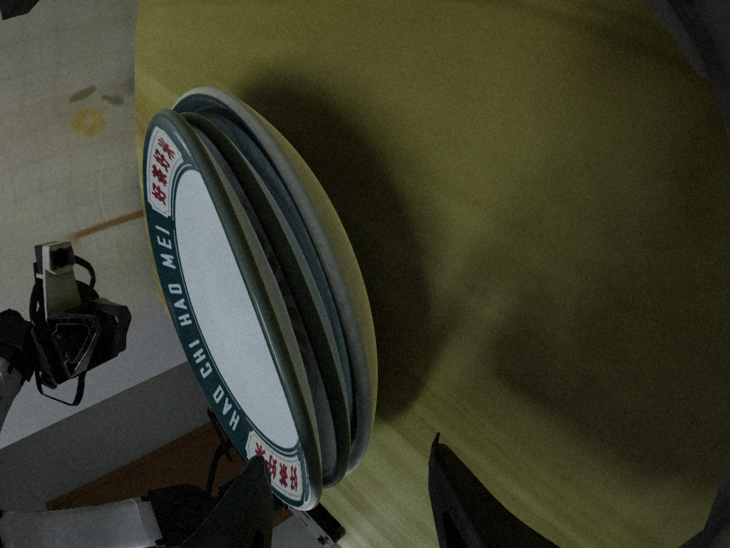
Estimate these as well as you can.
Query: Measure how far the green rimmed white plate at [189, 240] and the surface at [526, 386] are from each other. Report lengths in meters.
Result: 0.177 meters
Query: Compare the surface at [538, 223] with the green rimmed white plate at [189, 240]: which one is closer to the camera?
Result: the surface at [538, 223]
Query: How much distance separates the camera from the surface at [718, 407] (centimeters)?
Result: 6.1 centimeters
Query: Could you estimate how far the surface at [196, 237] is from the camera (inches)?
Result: 6.8 inches
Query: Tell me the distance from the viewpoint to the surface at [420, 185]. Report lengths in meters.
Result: 0.116 meters
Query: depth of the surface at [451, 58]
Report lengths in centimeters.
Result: 9.1 centimeters
